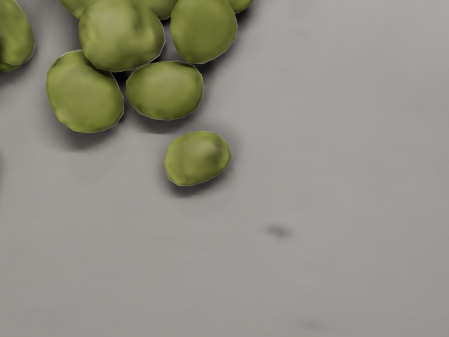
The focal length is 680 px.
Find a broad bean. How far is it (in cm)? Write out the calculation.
Position in the image: (187, 152)
Edge pixels: (164, 167), (229, 146)
Size in the image = sqrt((229 - 164)^2 + (167 - 146)^2) = 68 px
Real size: about 1.9 cm
Depth = focal length * real size / size in the image = 680 * 1.9 / 68 = 19.0 cm
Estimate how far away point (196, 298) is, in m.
0.195
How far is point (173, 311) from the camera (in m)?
0.195
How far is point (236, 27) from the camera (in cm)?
19.7
